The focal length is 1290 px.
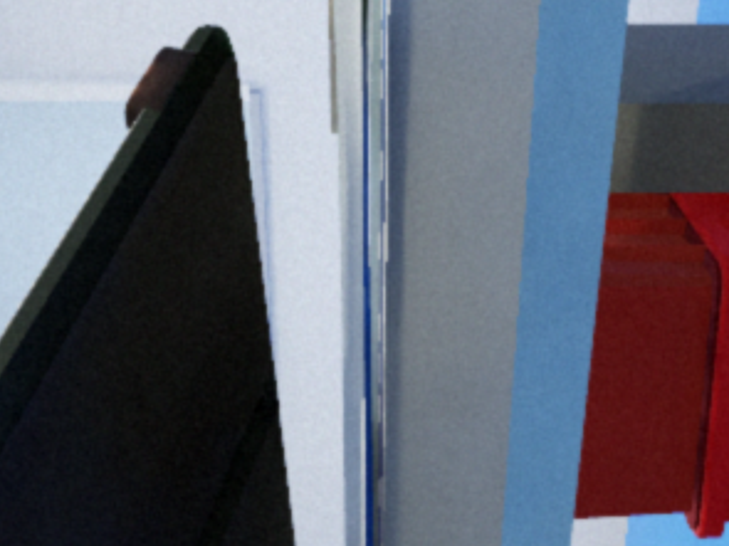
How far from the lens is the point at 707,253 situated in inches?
68.70

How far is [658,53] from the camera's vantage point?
6.366ft

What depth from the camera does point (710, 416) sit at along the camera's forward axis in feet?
5.794

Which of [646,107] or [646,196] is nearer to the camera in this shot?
[646,107]

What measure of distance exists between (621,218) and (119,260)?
1.610 m

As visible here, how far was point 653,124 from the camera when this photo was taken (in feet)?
5.728

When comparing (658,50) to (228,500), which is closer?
(228,500)

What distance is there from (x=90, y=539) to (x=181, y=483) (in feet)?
0.213

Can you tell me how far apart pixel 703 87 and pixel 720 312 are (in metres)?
0.320

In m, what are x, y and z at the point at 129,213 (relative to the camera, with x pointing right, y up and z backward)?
(-0.057, 0.014, -0.315)

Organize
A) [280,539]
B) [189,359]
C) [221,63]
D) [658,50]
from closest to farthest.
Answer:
[221,63] → [189,359] → [280,539] → [658,50]

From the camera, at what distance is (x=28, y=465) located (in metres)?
0.288

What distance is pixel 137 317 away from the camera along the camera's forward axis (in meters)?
0.332

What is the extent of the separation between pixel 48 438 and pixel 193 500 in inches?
4.89

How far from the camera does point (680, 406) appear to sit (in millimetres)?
1787

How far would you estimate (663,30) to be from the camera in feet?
6.728

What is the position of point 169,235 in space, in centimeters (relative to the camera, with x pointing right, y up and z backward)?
(-5.2, 1.0, -34.1)
